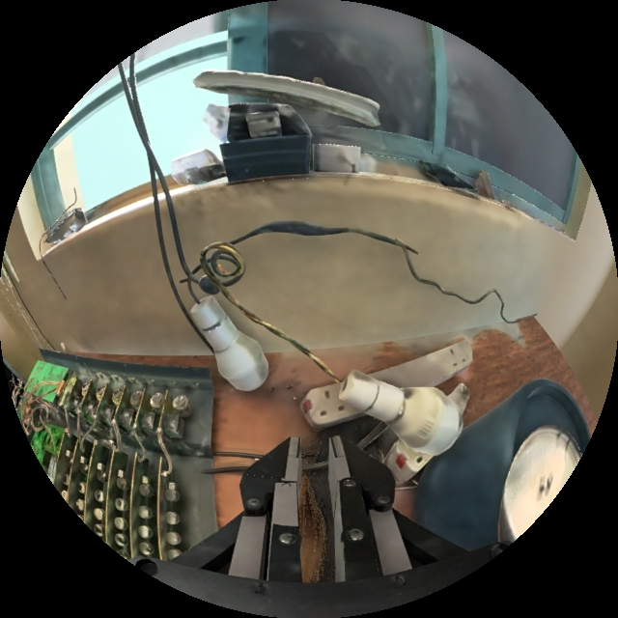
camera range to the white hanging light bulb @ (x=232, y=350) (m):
0.226
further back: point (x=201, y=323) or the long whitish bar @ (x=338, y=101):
point (x=201, y=323)
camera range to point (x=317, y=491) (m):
0.166
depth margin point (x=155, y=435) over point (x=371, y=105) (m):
0.059
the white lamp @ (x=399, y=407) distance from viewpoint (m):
0.170
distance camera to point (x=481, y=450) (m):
0.100
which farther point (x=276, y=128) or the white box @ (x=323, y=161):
white box @ (x=323, y=161)
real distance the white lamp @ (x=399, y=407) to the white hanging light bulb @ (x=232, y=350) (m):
0.184
